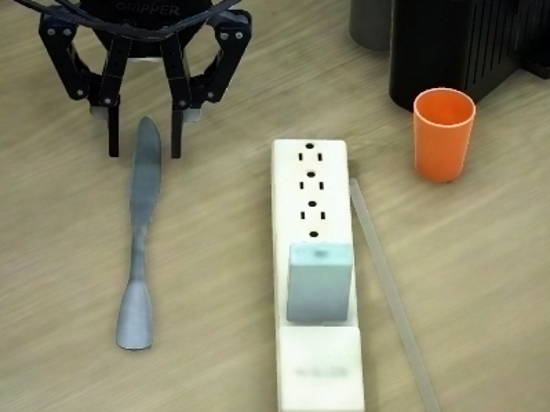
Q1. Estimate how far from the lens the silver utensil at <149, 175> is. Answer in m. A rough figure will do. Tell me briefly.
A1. That's 1.7 m.

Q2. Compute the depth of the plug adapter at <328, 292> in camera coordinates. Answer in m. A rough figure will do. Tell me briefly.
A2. 1.6 m from the camera.

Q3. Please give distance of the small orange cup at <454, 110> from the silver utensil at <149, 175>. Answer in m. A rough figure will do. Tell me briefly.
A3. It's about 0.2 m.

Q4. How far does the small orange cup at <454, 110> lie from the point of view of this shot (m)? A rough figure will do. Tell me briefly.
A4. Somewhere near 1.7 m.

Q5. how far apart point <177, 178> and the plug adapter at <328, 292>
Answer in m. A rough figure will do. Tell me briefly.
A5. Around 0.2 m, point to point.

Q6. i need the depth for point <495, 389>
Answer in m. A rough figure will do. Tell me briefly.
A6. It's roughly 1.6 m from the lens.

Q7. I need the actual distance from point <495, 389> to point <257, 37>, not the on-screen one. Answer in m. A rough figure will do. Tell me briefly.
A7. I'd say 0.4 m.

